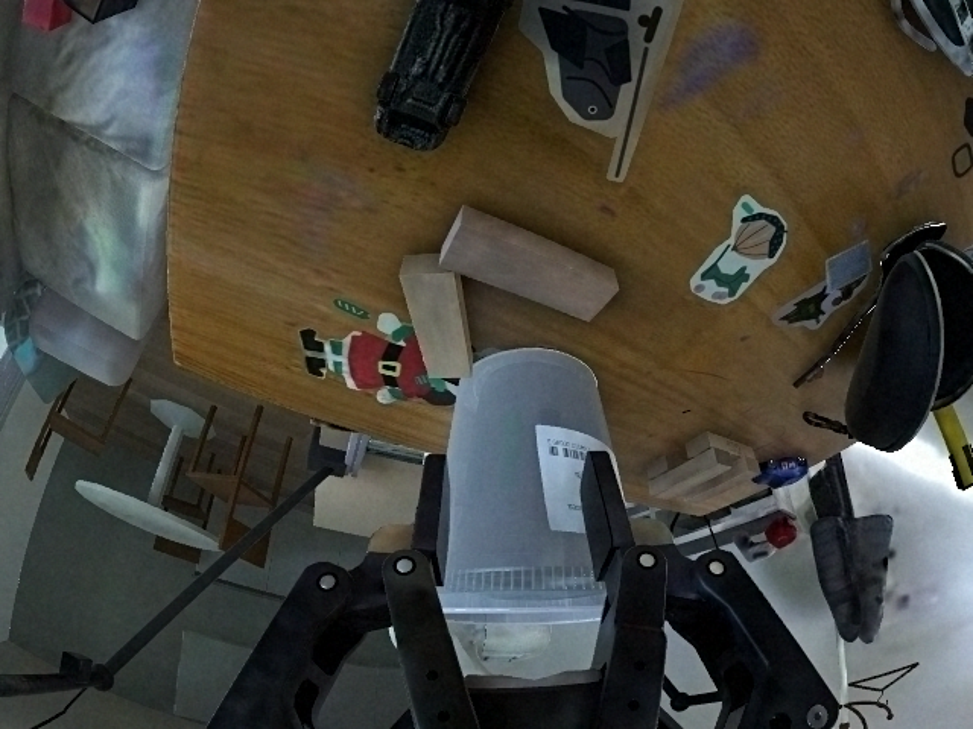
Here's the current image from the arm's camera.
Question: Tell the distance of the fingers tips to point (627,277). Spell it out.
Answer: one hundred ten millimetres

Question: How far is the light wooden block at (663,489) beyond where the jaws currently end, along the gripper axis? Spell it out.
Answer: one hundred twenty-seven millimetres

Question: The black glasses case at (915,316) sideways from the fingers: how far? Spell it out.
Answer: right by one hundred ninety-two millimetres

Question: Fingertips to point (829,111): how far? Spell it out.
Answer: one hundred eighty-nine millimetres

